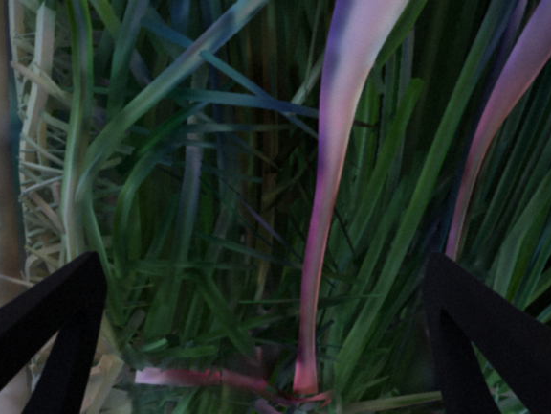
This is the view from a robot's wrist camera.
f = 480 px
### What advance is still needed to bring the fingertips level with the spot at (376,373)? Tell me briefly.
0.036 m in the pointing direction.

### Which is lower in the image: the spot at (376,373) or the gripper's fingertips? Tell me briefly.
In the image, the spot at (376,373) appears lower than the gripper's fingertips.

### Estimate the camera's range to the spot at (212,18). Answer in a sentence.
The camera is 0.158 m from the spot at (212,18).

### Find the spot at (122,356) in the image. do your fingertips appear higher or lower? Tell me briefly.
In the image, the fingertips appear higher than the spot at (122,356).

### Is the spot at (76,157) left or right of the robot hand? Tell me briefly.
Should be left.

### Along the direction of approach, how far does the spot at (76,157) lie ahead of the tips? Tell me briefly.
0.052 m ahead.

